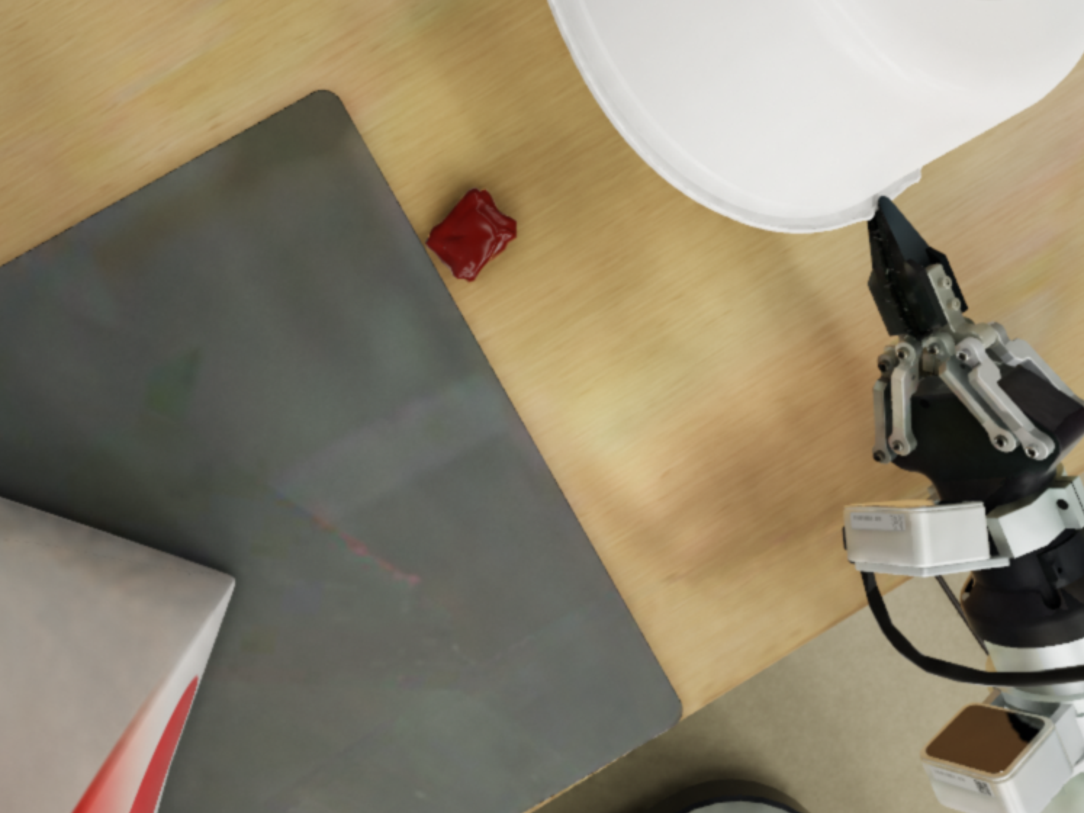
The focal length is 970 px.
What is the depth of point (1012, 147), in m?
0.54
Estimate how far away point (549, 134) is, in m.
0.52
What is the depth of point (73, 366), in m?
0.52
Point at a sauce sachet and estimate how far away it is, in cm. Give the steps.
Pixel: (469, 227)
Edges: (442, 263), (497, 209)
Apparent size = √((497 - 442)² + (263 - 209)²) = 77 px
Actual size ≈ 4.0 cm
Depth = focal length × actual size / apparent size = 970 × 4.0 / 77 = 50.4 cm
